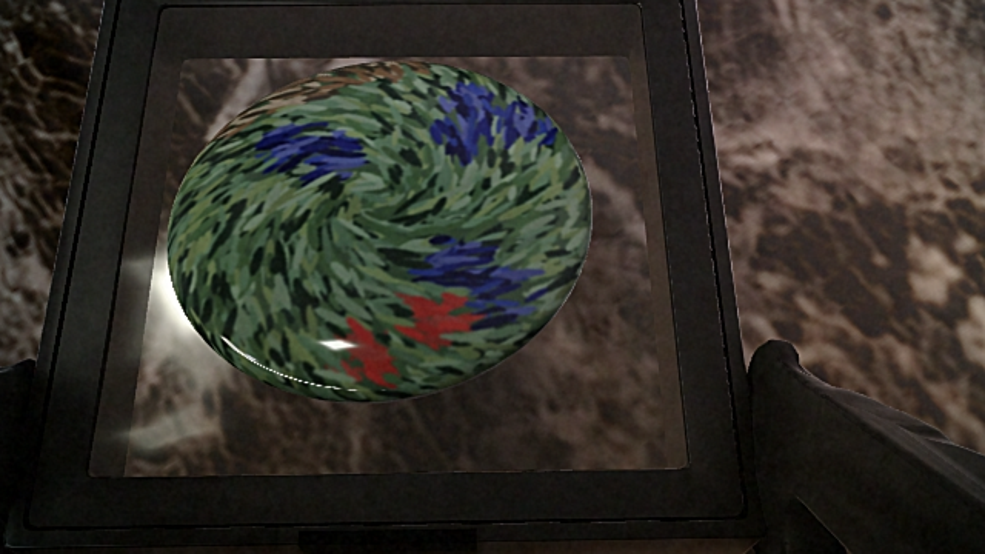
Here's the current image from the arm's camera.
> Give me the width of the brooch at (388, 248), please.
around 0.043 m
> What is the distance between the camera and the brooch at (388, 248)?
around 0.101 m
